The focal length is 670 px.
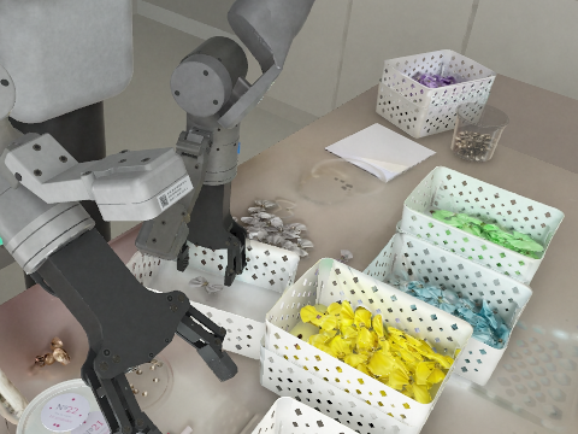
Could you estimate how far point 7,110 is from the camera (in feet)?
1.418

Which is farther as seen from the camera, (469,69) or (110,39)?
(469,69)

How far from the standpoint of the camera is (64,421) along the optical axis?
56.6 centimetres

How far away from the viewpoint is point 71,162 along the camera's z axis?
0.423m

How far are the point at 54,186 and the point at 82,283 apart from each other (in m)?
0.077

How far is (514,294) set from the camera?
2.711 ft

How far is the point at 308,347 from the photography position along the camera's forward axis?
25.44 inches

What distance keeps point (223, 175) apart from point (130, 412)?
33.5 centimetres

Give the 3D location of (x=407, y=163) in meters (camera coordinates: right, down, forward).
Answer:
(0.203, -0.092, 1.150)

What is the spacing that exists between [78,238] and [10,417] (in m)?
0.263

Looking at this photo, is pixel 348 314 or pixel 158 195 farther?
pixel 348 314

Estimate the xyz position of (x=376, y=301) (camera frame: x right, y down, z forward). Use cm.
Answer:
(9.7, 9.4, 74.6)

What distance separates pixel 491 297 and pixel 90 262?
1.821ft

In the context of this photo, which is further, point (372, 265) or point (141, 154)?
point (372, 265)

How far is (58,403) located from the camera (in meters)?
0.581

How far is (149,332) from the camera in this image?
457 mm

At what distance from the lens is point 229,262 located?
2.595 ft
